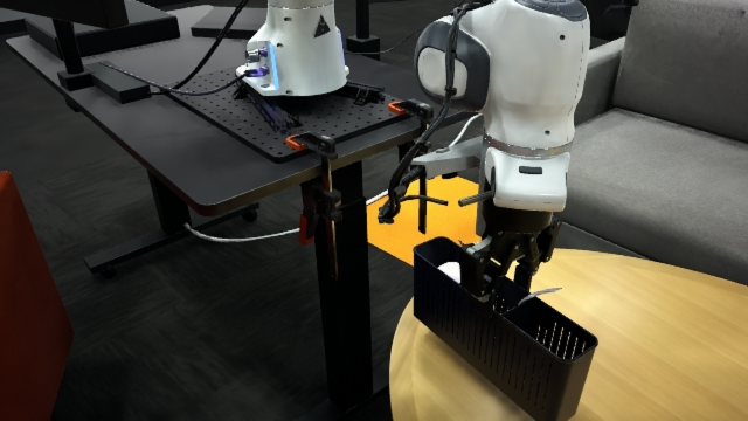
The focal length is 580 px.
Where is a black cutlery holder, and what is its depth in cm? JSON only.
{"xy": [443, 312], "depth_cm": 76.2}
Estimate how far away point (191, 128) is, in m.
1.023
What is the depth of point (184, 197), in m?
0.830
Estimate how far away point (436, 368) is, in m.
0.797
